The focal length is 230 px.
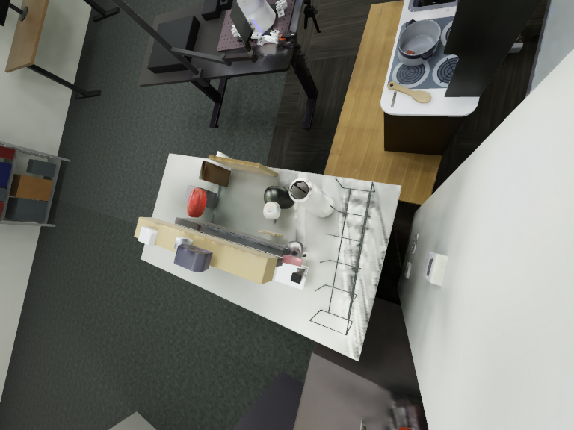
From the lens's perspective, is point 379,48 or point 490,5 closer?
point 490,5

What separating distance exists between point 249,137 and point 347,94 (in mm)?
1029

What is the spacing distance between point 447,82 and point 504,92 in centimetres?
108.8

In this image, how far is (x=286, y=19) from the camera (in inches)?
45.89

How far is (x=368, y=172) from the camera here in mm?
1337

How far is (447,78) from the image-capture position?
2.505 feet

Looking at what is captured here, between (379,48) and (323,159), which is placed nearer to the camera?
(379,48)

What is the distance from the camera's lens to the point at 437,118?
887mm

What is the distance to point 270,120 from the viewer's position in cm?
207.9

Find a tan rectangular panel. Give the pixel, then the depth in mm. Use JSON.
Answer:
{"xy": [239, 163], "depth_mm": 663}

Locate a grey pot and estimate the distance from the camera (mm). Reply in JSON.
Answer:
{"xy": [424, 40], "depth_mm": 804}

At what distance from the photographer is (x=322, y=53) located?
1952 mm

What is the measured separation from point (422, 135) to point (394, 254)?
816 millimetres

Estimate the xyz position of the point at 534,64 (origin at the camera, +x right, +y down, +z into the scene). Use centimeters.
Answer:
(87.0, -53.0, 79.9)

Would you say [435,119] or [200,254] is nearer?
[200,254]

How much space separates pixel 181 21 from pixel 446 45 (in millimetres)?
1585

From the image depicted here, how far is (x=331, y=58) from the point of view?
1.912 m

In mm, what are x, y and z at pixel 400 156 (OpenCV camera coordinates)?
(643, -331, 1278)

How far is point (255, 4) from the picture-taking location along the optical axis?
1.062 m

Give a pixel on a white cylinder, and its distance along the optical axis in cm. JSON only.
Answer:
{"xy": [318, 203], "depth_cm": 53.7}
